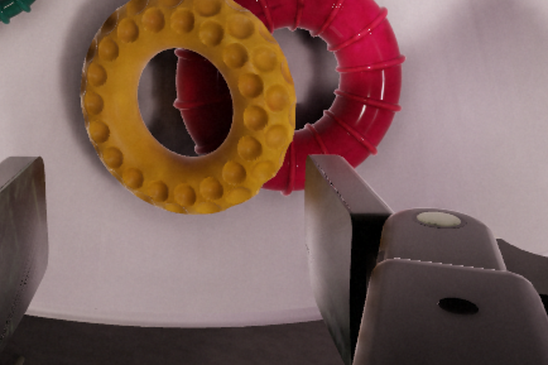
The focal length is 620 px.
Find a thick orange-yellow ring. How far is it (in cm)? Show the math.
Pixel: (184, 178)
Edges: (107, 18), (268, 179)
Size in the image = √((268 − 107)² + (179 − 18)²) = 228 px
Actual size ≈ 8.7 cm
Depth = focal length × actual size ÷ size in the image = 620 × 8.7 ÷ 228 = 23.7 cm
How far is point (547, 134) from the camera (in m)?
0.283
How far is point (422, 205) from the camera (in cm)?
28.3
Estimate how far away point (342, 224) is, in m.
0.082
